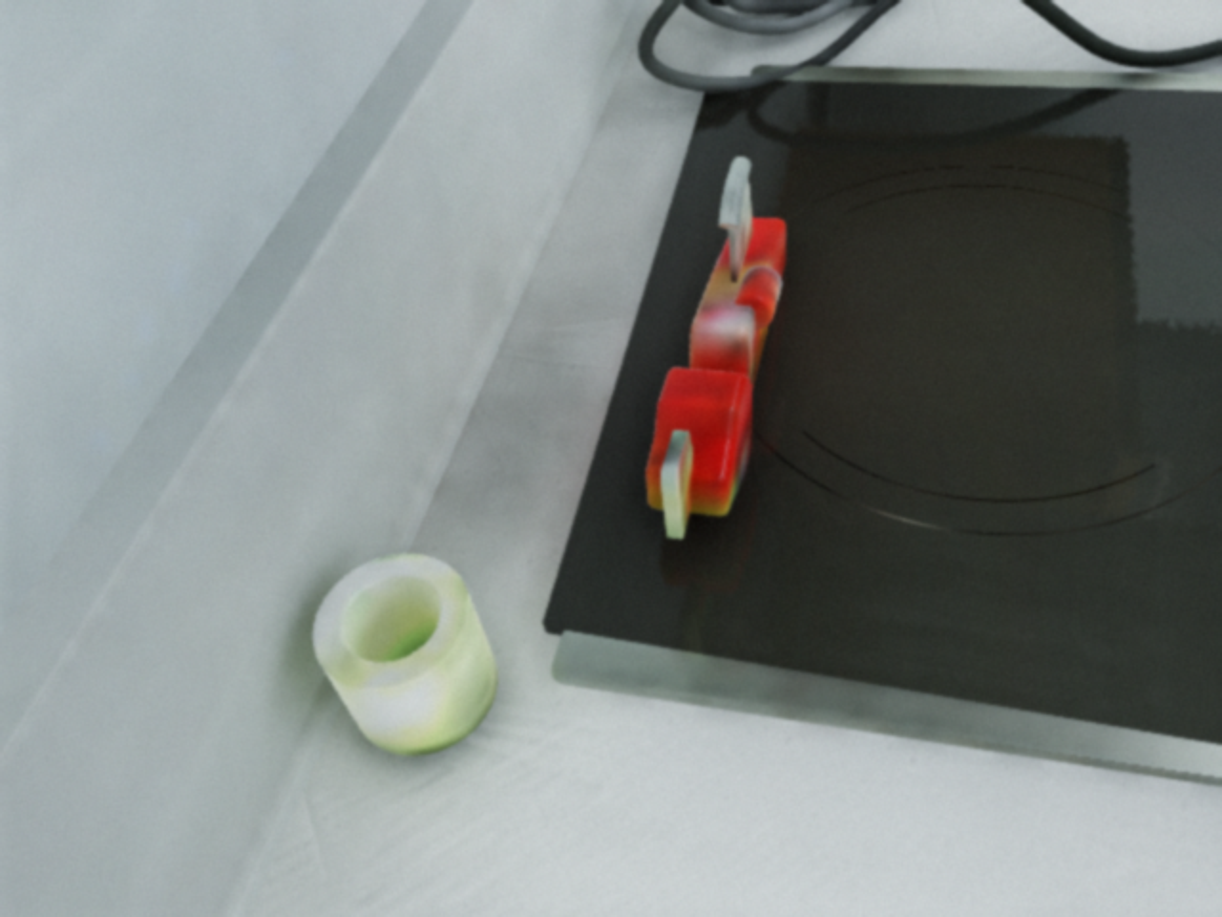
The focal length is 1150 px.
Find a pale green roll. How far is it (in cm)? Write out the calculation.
Position in the image: (401, 654)
Edges: (362, 564), (452, 744)
Apparent size = sqrt((452 - 362)^2 + (744 - 564)^2) = 201 px
Physical size ≈ 5.4 cm
Distance = focal length * physical size / apparent size = 1150 * 5.4 / 201 = 30.9 cm
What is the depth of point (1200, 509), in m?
0.33
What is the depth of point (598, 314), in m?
0.42
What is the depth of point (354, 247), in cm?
32.1
